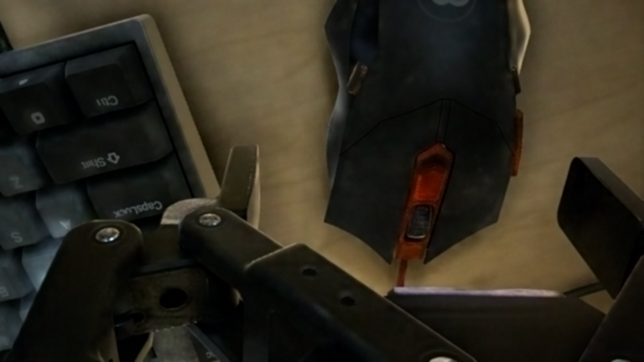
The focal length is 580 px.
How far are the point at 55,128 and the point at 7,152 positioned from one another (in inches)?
0.65

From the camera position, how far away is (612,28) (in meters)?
0.20

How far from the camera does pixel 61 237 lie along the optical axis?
0.682 ft

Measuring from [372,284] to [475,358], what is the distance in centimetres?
16.7

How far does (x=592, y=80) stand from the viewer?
0.691ft

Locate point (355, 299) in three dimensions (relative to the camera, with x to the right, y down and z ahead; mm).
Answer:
(5, 18, 88)

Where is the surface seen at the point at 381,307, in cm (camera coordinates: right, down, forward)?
(0.9, 1.9, 8.6)

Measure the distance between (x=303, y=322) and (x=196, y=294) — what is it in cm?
3.5

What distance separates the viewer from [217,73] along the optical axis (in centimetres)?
20.8

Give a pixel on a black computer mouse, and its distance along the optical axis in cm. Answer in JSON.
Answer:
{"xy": [444, 126], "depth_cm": 17.8}

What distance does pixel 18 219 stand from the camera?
19.8 cm

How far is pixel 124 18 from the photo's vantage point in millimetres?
199

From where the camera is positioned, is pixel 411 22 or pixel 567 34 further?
pixel 567 34

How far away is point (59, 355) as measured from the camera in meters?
0.08

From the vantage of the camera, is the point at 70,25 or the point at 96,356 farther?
the point at 70,25

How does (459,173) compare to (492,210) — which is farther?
(492,210)

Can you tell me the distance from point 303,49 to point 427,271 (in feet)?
0.36

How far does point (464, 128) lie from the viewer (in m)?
0.18
